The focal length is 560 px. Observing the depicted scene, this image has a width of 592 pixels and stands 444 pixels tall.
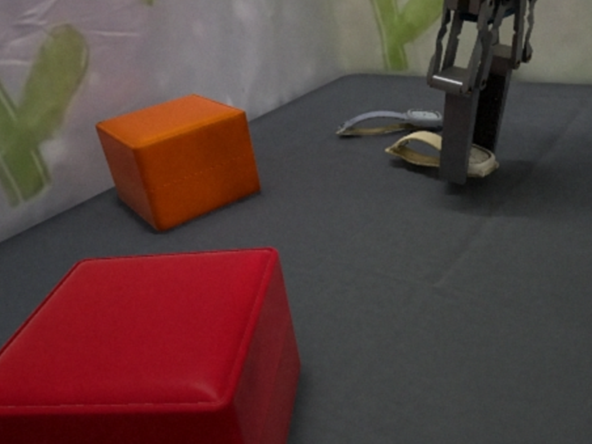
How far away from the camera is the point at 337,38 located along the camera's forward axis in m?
0.79

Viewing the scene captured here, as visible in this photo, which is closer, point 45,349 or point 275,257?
point 45,349

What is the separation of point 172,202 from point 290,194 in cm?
9.9

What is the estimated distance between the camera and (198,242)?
435 millimetres

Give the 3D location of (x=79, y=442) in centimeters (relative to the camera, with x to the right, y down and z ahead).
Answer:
(-7.4, 7.5, 19.8)

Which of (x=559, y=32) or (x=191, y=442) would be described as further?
(x=559, y=32)

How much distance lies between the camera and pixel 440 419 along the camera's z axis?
0.25m

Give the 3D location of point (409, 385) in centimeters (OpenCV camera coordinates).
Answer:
(5.5, 8.0, 27.3)

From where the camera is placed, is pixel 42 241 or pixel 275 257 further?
pixel 42 241

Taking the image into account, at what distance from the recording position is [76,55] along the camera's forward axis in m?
0.50

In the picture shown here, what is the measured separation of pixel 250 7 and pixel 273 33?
0.145ft

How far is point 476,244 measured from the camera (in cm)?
37.2

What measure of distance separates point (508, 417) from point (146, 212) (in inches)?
12.73

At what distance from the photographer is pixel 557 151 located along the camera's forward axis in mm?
479

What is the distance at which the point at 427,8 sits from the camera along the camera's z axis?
697 millimetres

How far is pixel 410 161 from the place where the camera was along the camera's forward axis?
0.48 meters

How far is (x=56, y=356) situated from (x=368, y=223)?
0.842 ft

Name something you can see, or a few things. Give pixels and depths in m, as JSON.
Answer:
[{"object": "orange box", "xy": [176, 161], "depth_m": 0.444}, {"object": "cream wristwatch", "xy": [426, 138], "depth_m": 0.463}]
